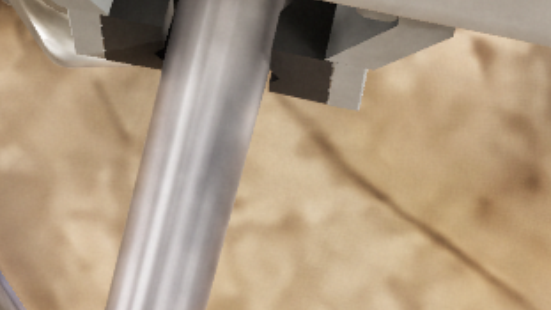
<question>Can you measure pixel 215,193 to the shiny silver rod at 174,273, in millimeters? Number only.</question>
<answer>14</answer>
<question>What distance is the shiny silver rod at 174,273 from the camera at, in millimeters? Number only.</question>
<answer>216</answer>
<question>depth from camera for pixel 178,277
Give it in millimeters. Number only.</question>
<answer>216</answer>
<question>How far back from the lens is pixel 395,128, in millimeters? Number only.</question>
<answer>412</answer>
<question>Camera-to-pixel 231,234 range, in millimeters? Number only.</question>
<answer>393</answer>
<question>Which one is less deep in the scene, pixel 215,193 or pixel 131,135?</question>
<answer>pixel 215,193</answer>
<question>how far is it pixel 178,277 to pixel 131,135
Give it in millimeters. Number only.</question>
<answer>194</answer>
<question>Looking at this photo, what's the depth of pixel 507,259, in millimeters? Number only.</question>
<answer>395</answer>
